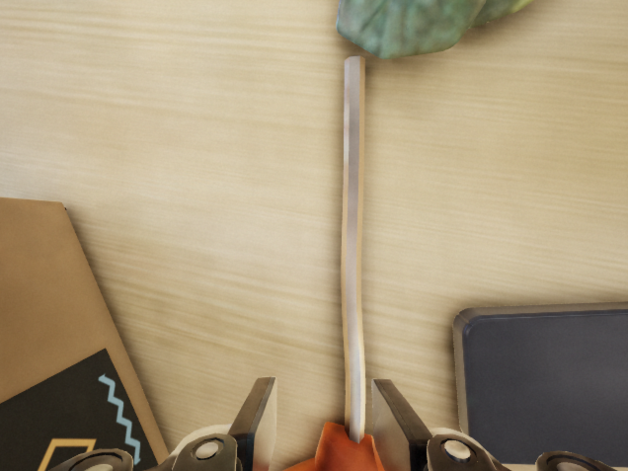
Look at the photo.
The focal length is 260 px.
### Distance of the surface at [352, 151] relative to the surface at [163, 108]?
9.8 centimeters.

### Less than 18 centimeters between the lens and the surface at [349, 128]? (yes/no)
Yes.

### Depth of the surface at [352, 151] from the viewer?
10.9 centimeters.

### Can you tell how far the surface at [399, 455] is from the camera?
6.6 centimeters.

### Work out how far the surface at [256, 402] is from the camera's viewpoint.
7.6 centimeters.

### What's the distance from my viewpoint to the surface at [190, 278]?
13.2 centimeters.

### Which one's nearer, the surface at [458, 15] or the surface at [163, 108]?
The surface at [458, 15].

